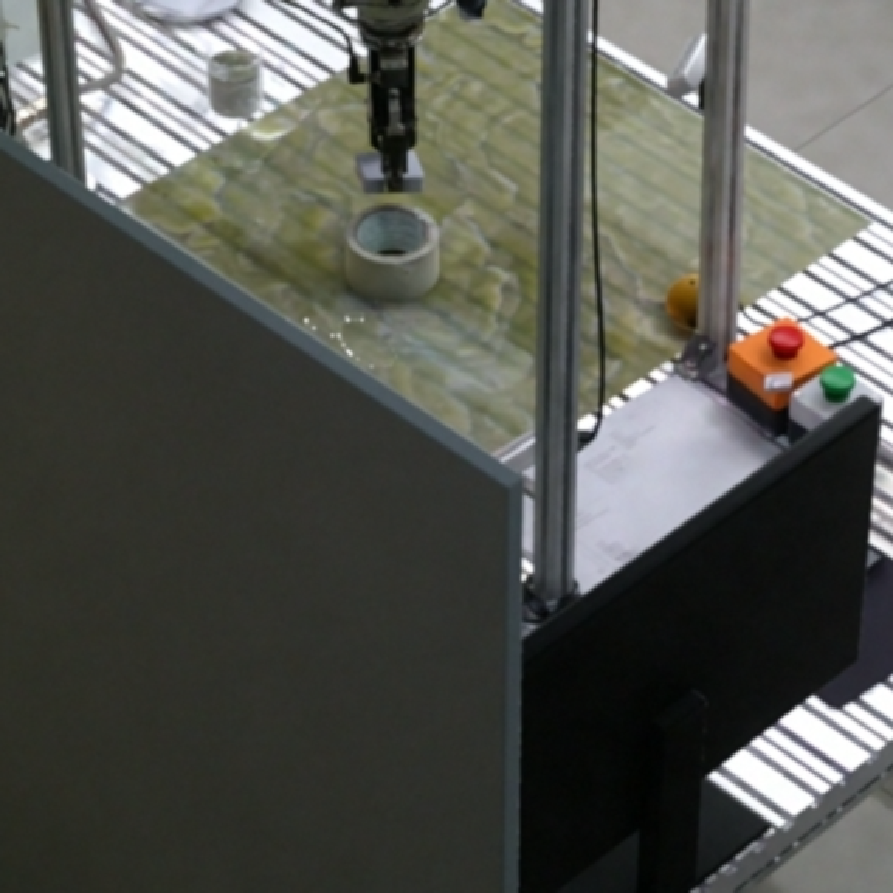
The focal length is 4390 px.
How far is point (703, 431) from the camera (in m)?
4.534
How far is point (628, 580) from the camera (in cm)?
374.9
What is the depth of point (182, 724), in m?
3.833
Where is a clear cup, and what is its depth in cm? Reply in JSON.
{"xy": [233, 96], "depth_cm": 487.0}
